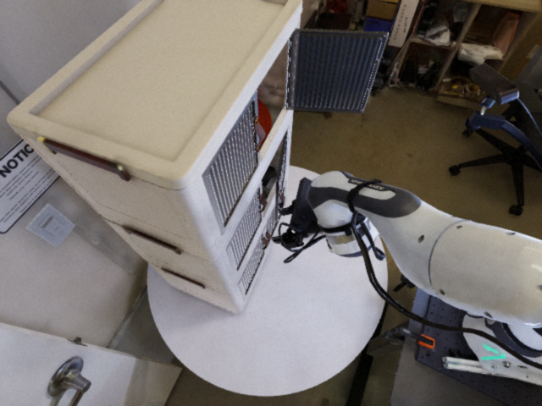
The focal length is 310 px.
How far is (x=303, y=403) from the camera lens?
1.548 metres

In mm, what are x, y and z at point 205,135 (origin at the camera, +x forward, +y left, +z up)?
(414, 88, 91)

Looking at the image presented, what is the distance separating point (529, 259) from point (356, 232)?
19.0 centimetres

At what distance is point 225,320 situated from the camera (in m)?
1.073

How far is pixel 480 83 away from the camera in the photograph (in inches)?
28.37

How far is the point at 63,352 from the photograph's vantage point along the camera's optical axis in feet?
2.397

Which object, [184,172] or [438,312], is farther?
[438,312]

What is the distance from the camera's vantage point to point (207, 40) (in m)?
0.546

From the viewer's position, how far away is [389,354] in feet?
5.435

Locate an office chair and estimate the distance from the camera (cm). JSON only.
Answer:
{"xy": [516, 209], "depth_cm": 204.1}

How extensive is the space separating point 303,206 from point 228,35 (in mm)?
380

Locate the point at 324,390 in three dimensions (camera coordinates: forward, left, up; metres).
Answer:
(1.577, -0.276, -0.962)

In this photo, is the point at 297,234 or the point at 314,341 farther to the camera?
the point at 314,341

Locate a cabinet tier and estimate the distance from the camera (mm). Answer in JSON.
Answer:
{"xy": [238, 252], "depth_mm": 793}

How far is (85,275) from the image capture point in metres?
0.941

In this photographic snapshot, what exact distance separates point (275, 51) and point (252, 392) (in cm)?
96.0

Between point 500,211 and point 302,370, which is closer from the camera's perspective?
point 302,370

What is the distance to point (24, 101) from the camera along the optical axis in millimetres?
450

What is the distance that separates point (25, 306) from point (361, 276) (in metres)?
1.025
